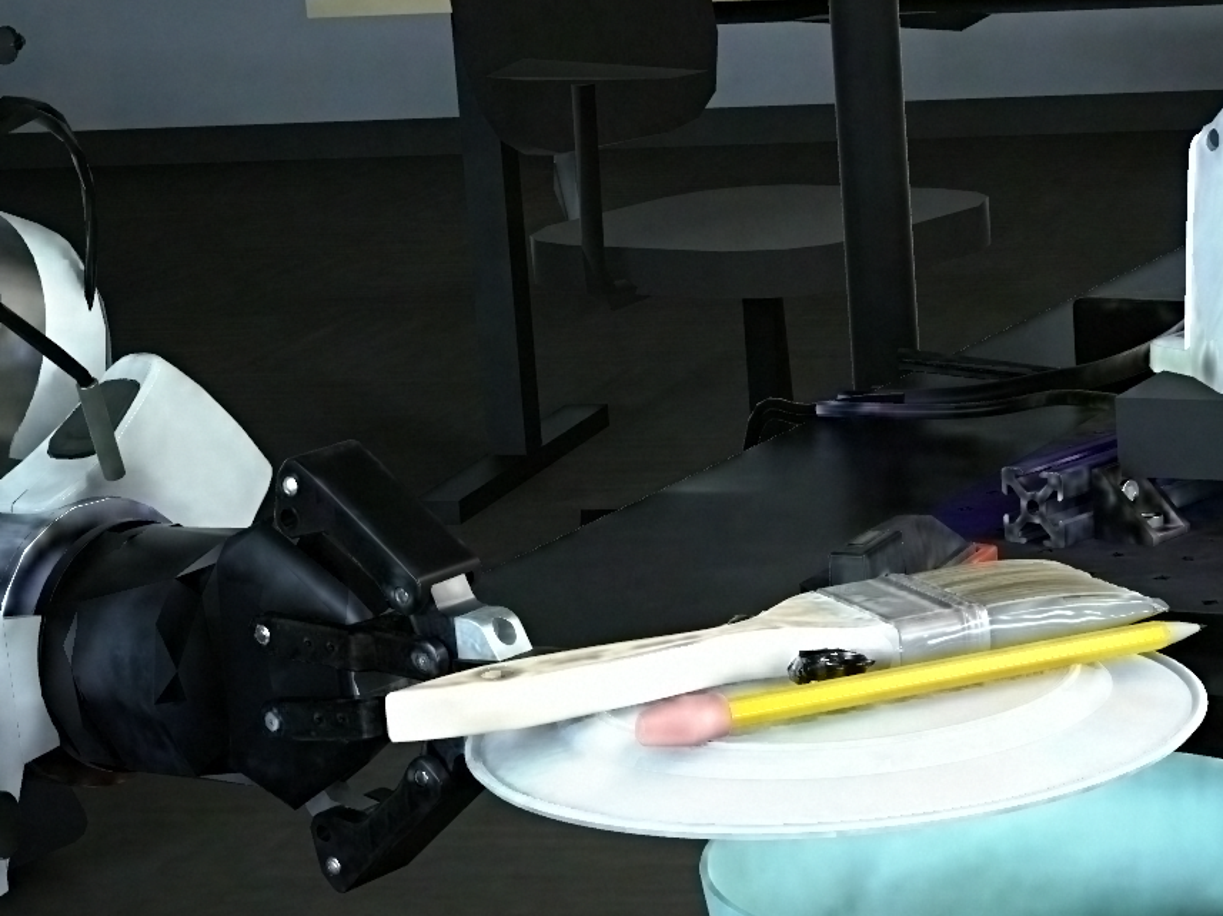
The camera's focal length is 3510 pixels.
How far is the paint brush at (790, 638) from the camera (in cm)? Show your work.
Physical span: about 19.8 cm
Opposite edges: (386, 712), (1106, 582)
Apparent span = sqrt((1106 - 386)^2 + (712 - 582)^2) = 732 px
Distance from the camera = focal length * physical span / apparent span = 3510 * 19.8 / 732 = 94.9 cm
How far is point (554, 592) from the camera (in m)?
1.197
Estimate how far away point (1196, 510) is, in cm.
120.5
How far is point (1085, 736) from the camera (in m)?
0.857
